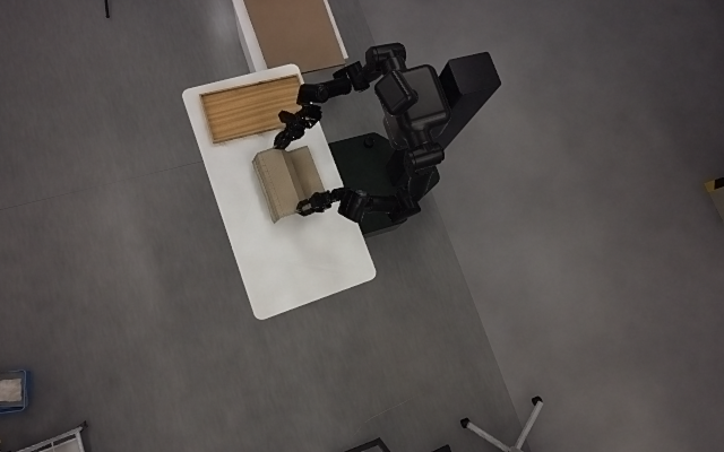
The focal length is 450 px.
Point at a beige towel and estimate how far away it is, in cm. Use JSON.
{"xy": [279, 191], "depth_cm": 207.1}
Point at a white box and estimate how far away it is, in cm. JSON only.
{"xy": [242, 12], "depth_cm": 273.5}
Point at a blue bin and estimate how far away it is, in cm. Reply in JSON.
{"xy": [28, 380], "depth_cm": 252.3}
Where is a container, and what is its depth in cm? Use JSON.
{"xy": [8, 375], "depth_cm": 247.1}
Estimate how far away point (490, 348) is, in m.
2.970
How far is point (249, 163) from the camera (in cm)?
218.9
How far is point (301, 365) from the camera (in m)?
2.776
